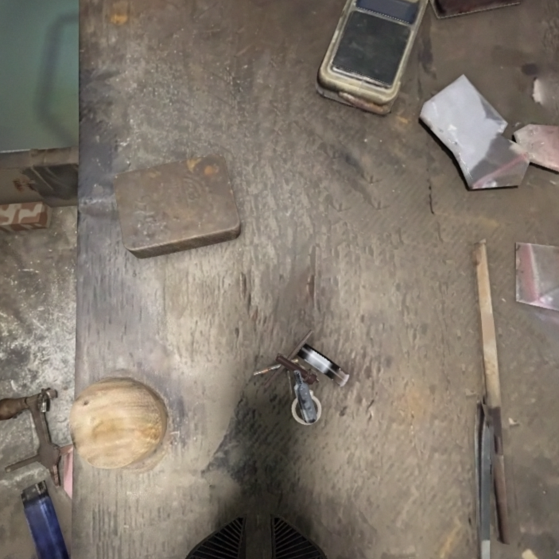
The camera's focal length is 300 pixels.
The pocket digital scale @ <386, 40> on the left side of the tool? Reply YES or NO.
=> NO
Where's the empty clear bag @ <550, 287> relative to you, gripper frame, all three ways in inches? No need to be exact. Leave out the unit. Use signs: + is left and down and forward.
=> (-9, -6, 2)
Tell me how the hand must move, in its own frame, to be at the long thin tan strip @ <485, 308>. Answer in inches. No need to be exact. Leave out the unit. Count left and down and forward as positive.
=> (-6, -5, 2)
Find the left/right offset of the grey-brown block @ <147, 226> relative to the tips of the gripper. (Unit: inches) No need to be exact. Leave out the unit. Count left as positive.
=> 3
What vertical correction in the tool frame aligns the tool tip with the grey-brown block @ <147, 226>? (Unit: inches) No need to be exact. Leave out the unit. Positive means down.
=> -8
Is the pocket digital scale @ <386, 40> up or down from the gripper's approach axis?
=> up
